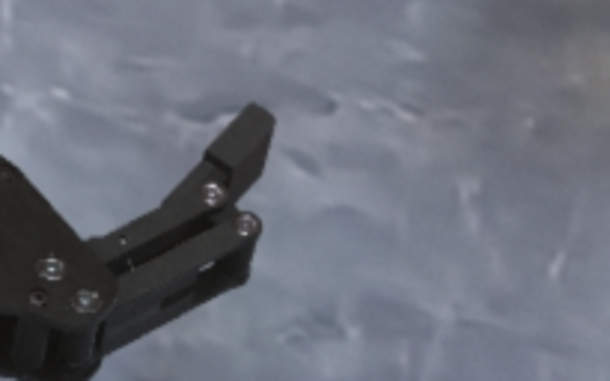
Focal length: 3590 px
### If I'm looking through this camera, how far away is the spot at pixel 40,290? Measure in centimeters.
73.2cm

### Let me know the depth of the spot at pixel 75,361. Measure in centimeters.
74.3cm

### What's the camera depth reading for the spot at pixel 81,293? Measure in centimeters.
73.3cm

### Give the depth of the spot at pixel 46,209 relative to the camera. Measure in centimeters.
74.3cm

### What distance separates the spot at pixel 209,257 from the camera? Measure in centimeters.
74.8cm

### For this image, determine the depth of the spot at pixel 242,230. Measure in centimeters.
75.4cm

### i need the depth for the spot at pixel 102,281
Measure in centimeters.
73.5cm

